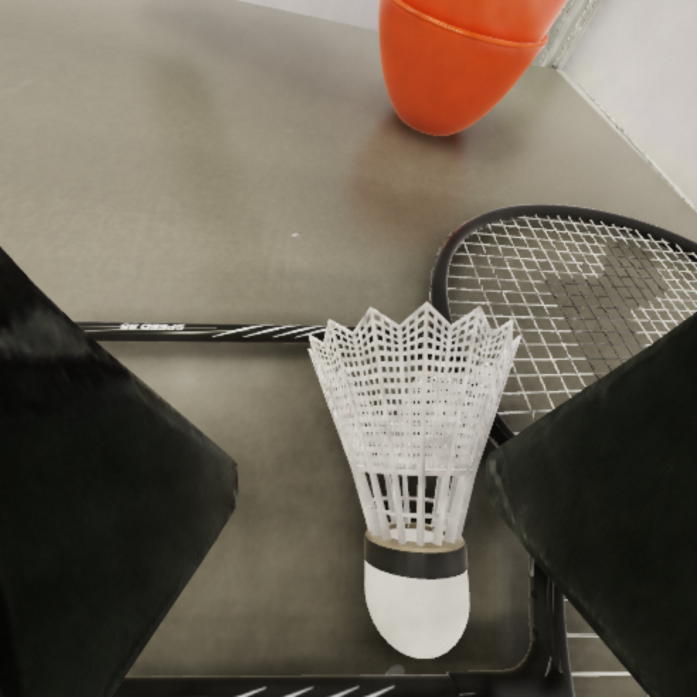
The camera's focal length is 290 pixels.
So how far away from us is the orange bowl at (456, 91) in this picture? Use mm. 201 mm
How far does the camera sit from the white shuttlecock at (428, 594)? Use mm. 64 mm
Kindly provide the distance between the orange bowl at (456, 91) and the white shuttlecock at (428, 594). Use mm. 266 mm
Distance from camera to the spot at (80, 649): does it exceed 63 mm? no
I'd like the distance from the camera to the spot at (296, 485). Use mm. 96 mm
